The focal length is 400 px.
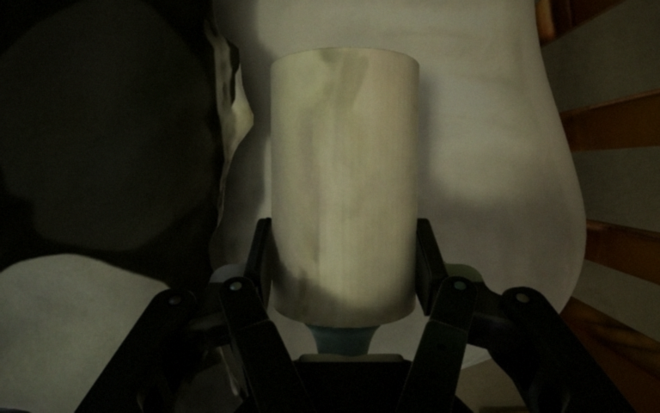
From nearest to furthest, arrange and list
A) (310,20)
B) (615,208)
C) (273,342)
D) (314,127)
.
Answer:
(273,342) → (314,127) → (310,20) → (615,208)

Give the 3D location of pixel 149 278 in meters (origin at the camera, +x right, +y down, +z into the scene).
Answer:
(-0.095, 0.038, 0.207)

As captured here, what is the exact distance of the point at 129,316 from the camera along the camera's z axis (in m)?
0.214

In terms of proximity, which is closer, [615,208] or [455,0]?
[455,0]

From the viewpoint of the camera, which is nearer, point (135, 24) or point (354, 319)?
point (354, 319)

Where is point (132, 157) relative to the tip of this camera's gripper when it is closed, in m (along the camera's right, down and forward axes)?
(-0.106, -0.035, 0.020)

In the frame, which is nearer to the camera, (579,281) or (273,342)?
(273,342)

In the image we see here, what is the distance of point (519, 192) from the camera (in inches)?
11.28

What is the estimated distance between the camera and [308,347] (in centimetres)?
31.2

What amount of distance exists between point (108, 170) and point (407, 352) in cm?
25.6

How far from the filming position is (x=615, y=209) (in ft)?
3.480

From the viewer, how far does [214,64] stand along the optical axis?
21.0cm

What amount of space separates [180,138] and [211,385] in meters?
0.161

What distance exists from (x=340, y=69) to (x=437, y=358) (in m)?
0.097

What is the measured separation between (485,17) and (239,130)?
0.192 m

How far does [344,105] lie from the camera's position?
0.454ft

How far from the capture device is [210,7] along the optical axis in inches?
8.46

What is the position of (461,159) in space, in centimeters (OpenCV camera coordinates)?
(9.3, -3.3, 28.0)

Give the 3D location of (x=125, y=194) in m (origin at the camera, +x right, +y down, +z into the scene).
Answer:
(-0.104, -0.006, 0.201)

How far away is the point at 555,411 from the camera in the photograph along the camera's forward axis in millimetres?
116

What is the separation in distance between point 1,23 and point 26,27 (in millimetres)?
15

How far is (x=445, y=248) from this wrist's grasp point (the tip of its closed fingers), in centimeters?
13.7

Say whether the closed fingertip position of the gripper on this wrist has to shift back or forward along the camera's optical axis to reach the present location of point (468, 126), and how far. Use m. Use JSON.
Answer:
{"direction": "forward", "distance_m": 0.098}

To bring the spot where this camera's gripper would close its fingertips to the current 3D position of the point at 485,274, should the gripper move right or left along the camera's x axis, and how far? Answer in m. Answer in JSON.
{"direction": "right", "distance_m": 0.111}

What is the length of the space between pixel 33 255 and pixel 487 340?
0.211 m

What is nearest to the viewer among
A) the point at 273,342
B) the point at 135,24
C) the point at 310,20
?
the point at 273,342

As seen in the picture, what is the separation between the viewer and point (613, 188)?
41.55 inches
